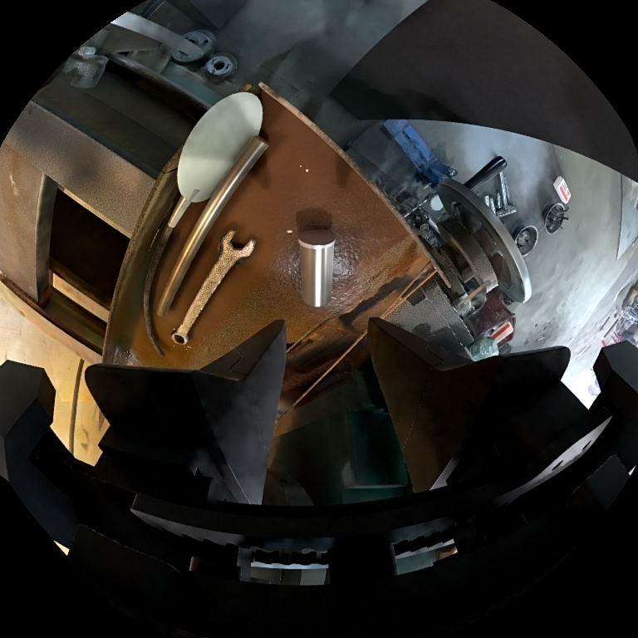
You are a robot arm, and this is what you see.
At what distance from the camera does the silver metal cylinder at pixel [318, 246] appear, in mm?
The camera is 130 mm from the silver metal cylinder at pixel [318, 246].
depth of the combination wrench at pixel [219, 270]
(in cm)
It's about 15.4 cm away.
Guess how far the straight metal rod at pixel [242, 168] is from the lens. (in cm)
Approximately 10.7 cm.
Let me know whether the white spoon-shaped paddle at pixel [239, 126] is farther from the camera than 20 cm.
No
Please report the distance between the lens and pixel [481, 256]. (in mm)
Roughly 203 mm from the viewpoint.
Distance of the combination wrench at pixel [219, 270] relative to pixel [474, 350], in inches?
I get 29.9 in.
